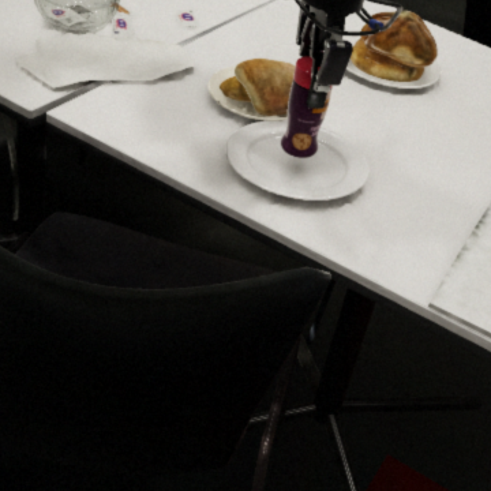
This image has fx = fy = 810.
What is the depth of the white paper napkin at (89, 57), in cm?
116.9
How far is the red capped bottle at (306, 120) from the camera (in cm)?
102.4
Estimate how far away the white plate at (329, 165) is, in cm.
104.9
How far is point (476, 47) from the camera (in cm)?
152.1
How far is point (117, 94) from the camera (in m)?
1.113
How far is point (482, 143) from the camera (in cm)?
122.4
